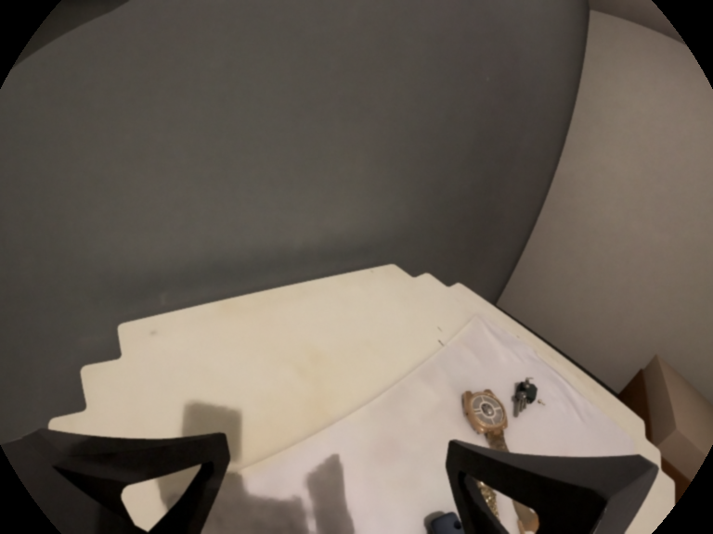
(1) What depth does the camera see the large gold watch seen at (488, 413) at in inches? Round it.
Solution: About 10 in
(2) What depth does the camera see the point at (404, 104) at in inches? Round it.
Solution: About 16 in
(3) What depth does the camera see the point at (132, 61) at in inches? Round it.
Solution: About 6 in
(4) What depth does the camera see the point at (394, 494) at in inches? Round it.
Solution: About 7 in
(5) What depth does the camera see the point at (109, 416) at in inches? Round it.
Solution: About 6 in
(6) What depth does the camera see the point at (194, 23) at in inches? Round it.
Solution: About 6 in
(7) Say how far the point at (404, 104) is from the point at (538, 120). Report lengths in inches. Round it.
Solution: About 36 in
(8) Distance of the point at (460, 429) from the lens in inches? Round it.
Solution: About 10 in
